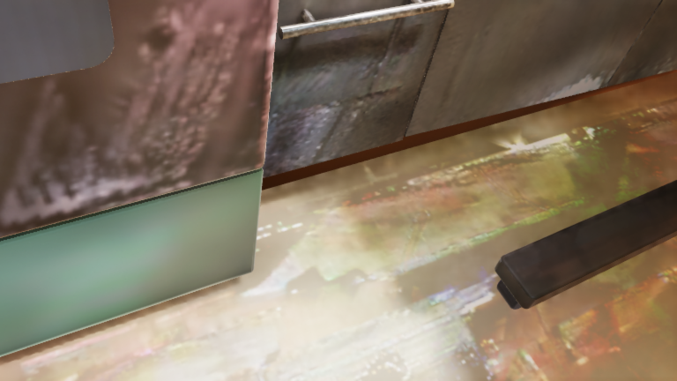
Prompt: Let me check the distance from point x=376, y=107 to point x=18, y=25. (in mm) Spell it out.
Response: Four hundred seventy-one millimetres

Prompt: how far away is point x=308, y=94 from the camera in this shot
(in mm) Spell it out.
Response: Seven hundred eight millimetres

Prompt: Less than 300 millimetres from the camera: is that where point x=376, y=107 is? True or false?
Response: False

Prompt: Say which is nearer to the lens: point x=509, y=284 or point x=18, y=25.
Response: Point x=18, y=25

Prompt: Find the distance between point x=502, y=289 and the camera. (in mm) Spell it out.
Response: Eight hundred fifty-nine millimetres

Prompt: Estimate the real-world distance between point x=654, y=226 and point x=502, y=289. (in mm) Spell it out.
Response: Two hundred forty-three millimetres

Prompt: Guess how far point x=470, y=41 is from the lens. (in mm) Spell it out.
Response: Seven hundred seventy-eight millimetres

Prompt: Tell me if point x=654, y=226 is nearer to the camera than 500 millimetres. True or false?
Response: False

